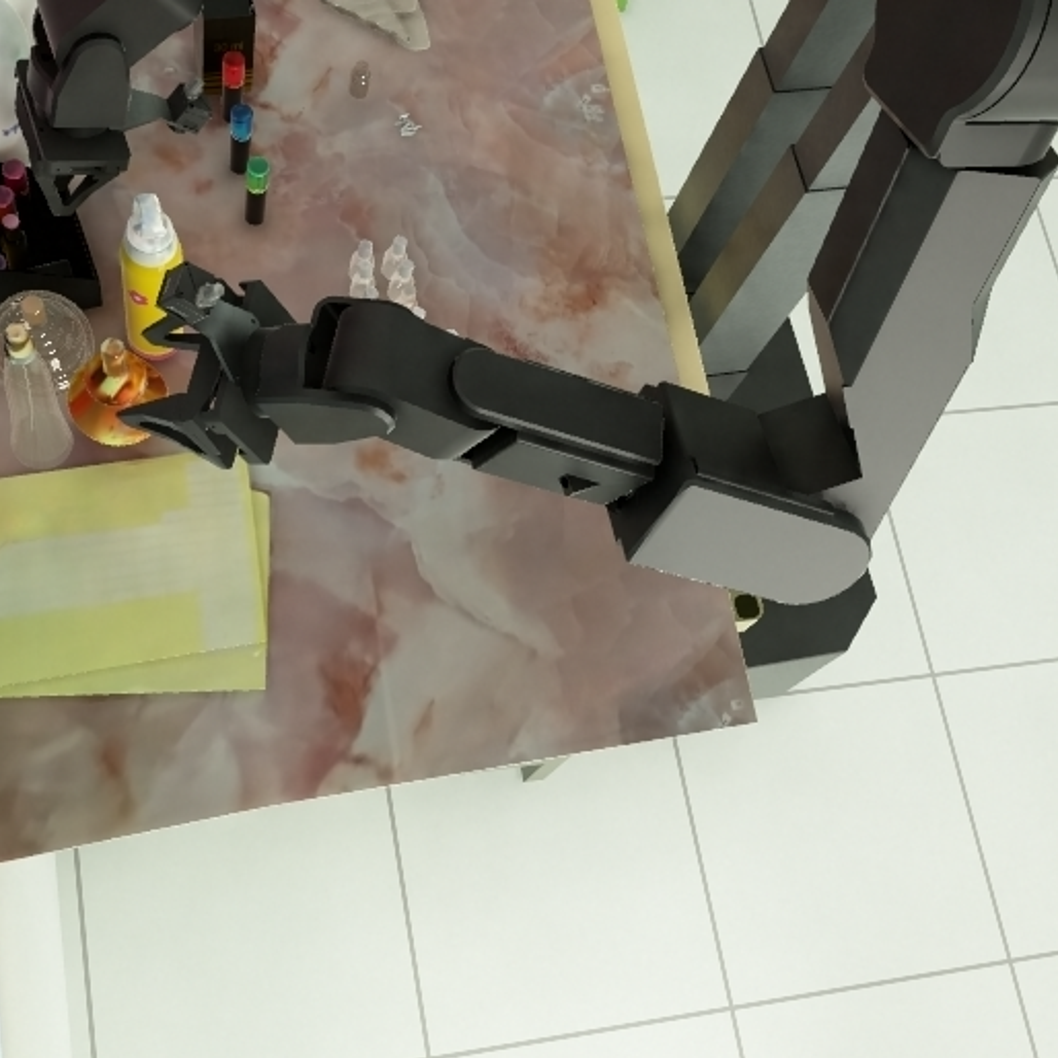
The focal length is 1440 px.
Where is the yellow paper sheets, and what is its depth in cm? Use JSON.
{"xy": [85, 585], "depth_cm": 116.2}
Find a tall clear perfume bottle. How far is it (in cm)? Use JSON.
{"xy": [46, 431], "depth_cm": 114.1}
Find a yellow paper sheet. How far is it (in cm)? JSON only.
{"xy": [184, 667], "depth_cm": 115.6}
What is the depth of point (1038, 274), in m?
2.309
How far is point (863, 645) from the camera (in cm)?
205.5
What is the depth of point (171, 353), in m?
1.237
